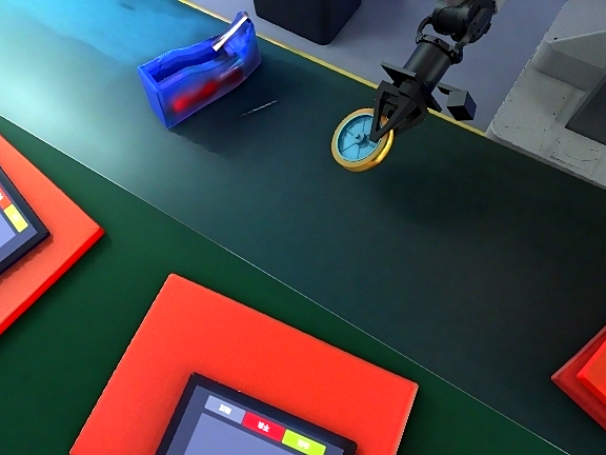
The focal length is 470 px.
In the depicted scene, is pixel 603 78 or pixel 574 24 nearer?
pixel 603 78

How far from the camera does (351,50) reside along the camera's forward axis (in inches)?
74.82

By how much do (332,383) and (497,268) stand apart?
30.2 centimetres

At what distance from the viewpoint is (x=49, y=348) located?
2.372ft

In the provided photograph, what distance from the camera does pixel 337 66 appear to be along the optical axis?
6.152 feet

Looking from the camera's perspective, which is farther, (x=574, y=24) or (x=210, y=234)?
(x=574, y=24)

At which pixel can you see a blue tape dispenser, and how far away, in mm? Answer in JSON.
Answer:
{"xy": [169, 84], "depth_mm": 779}

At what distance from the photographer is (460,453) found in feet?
2.08

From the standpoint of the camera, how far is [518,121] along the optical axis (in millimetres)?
1443

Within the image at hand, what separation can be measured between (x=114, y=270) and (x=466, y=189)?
588 millimetres

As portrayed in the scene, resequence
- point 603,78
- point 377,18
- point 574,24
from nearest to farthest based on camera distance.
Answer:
point 603,78 < point 574,24 < point 377,18

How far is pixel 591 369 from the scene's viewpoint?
586 millimetres

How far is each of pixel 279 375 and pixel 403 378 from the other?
0.562ft

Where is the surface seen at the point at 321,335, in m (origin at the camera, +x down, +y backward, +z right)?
(0.160, -0.702, 0.027)

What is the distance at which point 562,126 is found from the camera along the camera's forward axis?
4.689 feet

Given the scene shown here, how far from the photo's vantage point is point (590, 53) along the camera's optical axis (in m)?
1.36

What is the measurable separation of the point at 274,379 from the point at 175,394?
14.3 cm

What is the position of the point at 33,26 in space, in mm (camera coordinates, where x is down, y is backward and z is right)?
(-425, -982, -572)

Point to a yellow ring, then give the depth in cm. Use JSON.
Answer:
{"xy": [354, 151], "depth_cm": 73.5}
